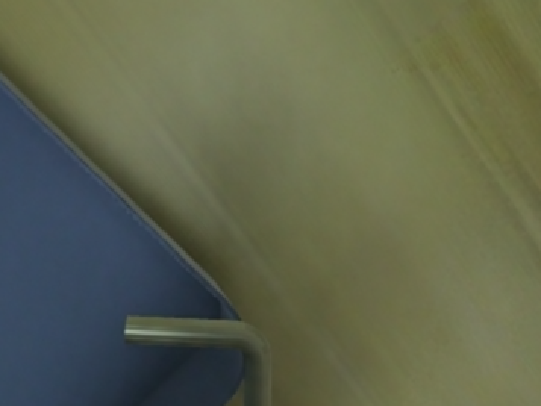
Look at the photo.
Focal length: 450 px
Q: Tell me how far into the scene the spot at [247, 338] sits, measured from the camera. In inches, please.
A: 3.2
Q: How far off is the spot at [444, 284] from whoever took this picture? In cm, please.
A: 19.0
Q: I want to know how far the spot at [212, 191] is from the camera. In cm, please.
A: 17.3
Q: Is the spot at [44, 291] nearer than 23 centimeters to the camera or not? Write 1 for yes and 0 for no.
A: 1
